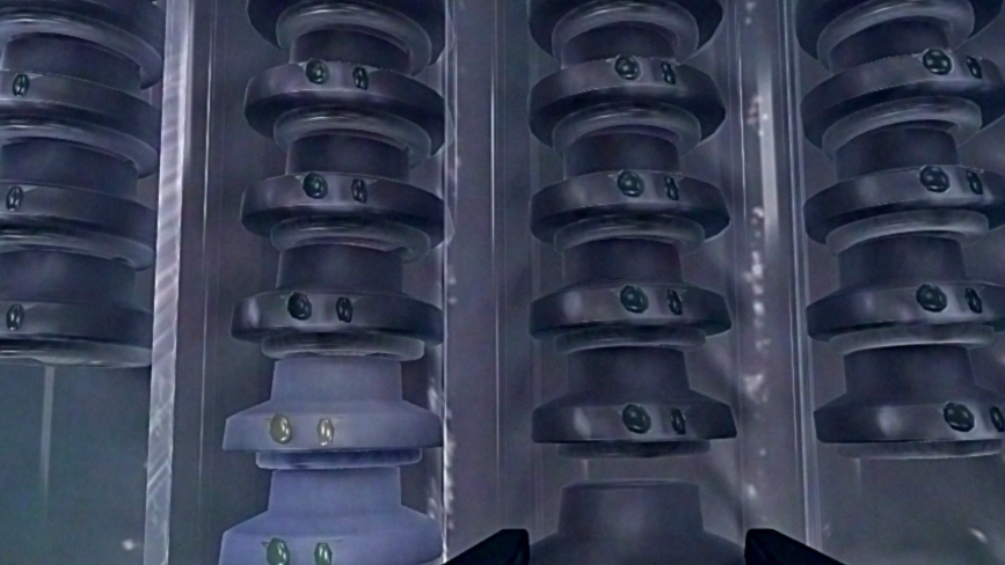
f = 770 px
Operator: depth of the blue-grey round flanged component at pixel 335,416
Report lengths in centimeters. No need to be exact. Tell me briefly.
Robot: The depth of the blue-grey round flanged component at pixel 335,416 is 13cm.
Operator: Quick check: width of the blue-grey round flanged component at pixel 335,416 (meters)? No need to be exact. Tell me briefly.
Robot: The width across the blue-grey round flanged component at pixel 335,416 works out to 0.02m.
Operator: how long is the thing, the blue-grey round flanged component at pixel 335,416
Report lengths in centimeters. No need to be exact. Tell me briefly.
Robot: The estimated length of the blue-grey round flanged component at pixel 335,416 is 3cm.
